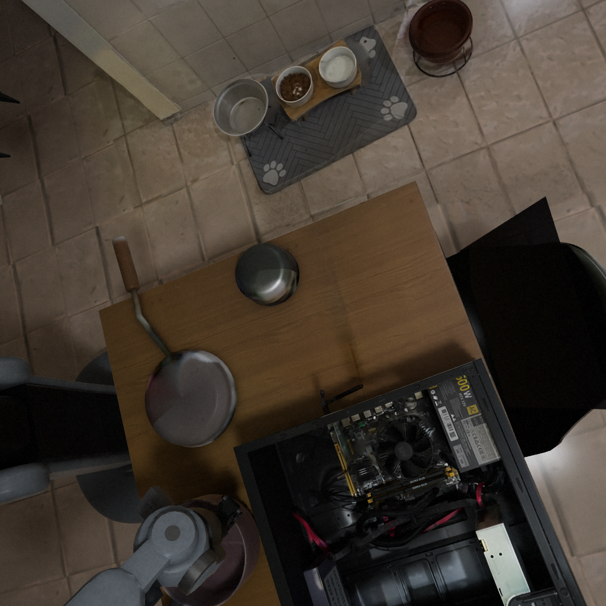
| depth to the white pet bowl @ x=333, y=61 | 1.917 metres |
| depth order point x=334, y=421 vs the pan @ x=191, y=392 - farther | the pan @ x=191, y=392 |
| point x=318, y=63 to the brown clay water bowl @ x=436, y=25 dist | 0.403 metres |
